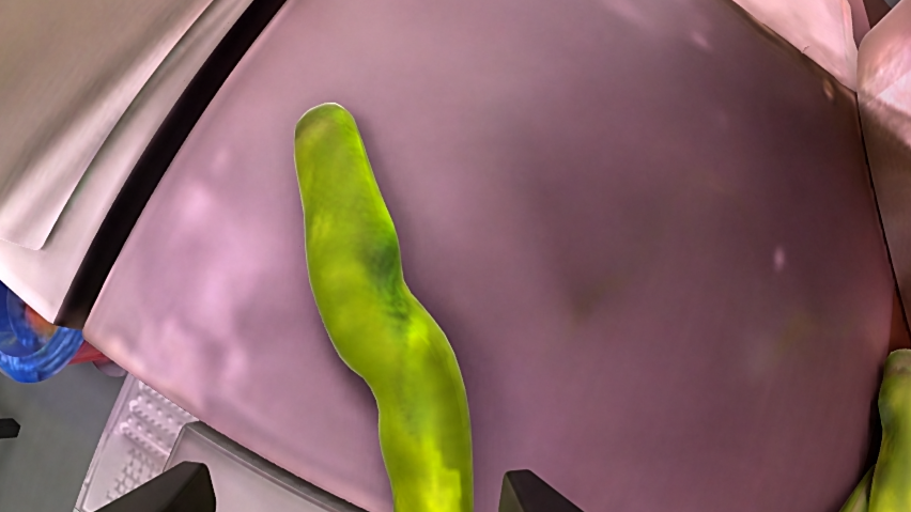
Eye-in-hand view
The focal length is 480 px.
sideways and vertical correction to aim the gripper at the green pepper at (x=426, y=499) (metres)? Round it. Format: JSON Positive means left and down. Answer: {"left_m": -0.01, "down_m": 0.02}
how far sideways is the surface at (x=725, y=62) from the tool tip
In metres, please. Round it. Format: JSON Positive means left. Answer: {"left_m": -0.15}
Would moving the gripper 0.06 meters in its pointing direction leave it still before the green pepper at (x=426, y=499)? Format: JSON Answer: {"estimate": false}
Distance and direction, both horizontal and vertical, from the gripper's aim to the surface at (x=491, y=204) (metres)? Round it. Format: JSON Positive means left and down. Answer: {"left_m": -0.04, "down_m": -0.04}
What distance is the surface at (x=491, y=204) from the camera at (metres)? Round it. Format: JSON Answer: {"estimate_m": 0.14}
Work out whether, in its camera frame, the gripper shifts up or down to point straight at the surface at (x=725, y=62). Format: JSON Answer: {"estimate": "up"}
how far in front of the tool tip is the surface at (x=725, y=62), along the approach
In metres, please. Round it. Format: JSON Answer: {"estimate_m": 0.11}
